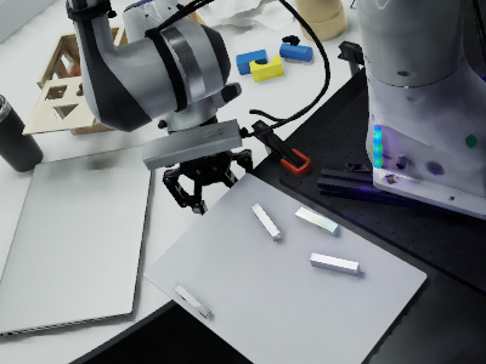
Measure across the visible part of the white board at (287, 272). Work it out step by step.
Real size ≈ 17.5 cm
Endpoints: (232, 345), (320, 230)
Size in pixels = √((320 − 232)² + (345 − 230)²) = 145 px
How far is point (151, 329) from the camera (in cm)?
173.2
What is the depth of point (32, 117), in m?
1.09
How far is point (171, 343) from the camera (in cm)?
169.2
